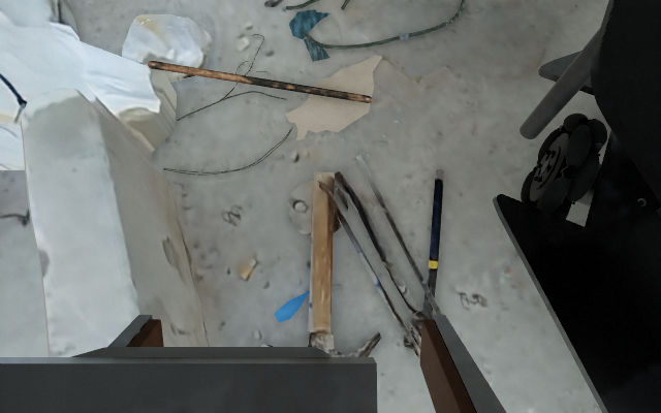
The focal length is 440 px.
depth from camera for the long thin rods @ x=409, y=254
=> 21.0 in
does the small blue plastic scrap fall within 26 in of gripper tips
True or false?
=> True
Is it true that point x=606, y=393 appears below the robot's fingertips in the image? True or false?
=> True
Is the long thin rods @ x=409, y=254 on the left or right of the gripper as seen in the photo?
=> Right
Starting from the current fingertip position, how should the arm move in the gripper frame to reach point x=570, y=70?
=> 8.4 in to the right; 3.5 in up; 10.8 in forward
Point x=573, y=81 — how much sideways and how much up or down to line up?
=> 8.6 in to the right; 3.2 in up
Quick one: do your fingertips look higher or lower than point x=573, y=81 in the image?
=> Lower
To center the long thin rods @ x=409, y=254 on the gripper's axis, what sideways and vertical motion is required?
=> 4.2 in to the right; 4.7 in down
